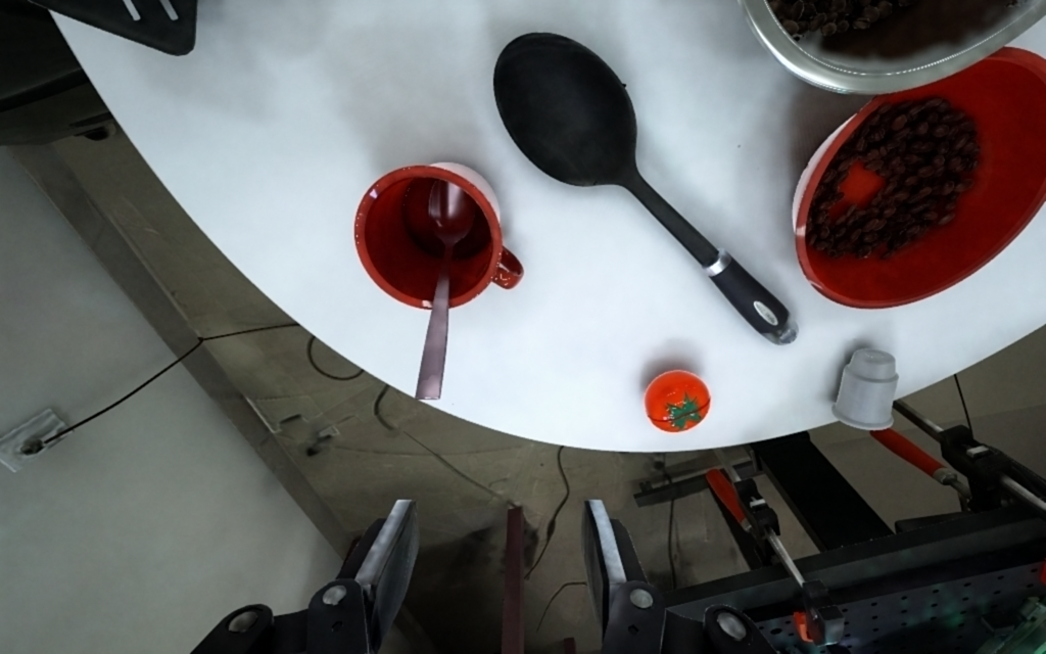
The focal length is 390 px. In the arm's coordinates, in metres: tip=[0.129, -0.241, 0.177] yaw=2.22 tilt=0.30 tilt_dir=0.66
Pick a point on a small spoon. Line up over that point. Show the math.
Small spoon: pixel (447, 217)
Going straight down, the gripper lands at: (512, 287)
Gap right in the image ≈ -0.049 m
Gap up in the image ≈ 0.066 m
Image right, in the arm's axes = (cos(yaw), sin(yaw)) = (cos(2.22), sin(2.22)) = (-0.605, 0.797)
Image up, in the arm's axes = (-sin(yaw), cos(yaw)) = (-0.797, -0.605)
Move = gap right · image right + gap up · image up = -0.049 · (-0.605, 0.797) + 0.066 · (-0.797, -0.605) = (-0.023, -0.079) m
Goal = tip + move = (0.129, -0.241) + (-0.023, -0.079) = (0.106, -0.320) m
Length of the move = √((-0.023)² + (-0.079)²) = 0.082 m
Lined up before the move (within 0.02 m)? 0.082 ≥ 0.02, so no
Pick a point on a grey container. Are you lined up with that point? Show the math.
Grey container: pixel (858, 406)
Going straight down, the gripper lands at: (512, 287)
Gap right in the image ≈ 0.324 m
Gap up in the image ≈ -0.108 m
Image right, in the arm's axes = (cos(yaw), sin(yaw)) = (cos(2.22), sin(2.22)) = (-0.605, 0.797)
Image up, in the arm's axes = (-sin(yaw), cos(yaw)) = (-0.797, -0.605)
Move = gap right · image right + gap up · image up = 0.324 · (-0.605, 0.797) + (-0.108) · (-0.797, -0.605) = (-0.110, 0.324) m
Goal = tip + move = (0.129, -0.241) + (-0.110, 0.324) = (0.019, 0.083) m
Length of the move = √((-0.110)² + 0.324²) = 0.342 m
Lined up (within 0.02 m)? 0.342 ≥ 0.02, so no
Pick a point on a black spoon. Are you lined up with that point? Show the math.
Black spoon: pixel (580, 119)
Going straight down, the gripper lands at: (512, 287)
Gap right in the image ≈ 0.051 m
Gap up in the image ≈ 0.132 m
Image right, in the arm's axes = (cos(yaw), sin(yaw)) = (cos(2.22), sin(2.22)) = (-0.605, 0.797)
Image up, in the arm's axes = (-sin(yaw), cos(yaw)) = (-0.797, -0.605)
Move = gap right · image right + gap up · image up = 0.051 · (-0.605, 0.797) + 0.132 · (-0.797, -0.605) = (-0.136, -0.039) m
Goal = tip + move = (0.129, -0.241) + (-0.136, -0.039) = (-0.007, -0.280) m
Length of the move = √((-0.136)² + (-0.039)²) = 0.141 m
Lined up (within 0.02 m)? 0.141 ≥ 0.02, so no
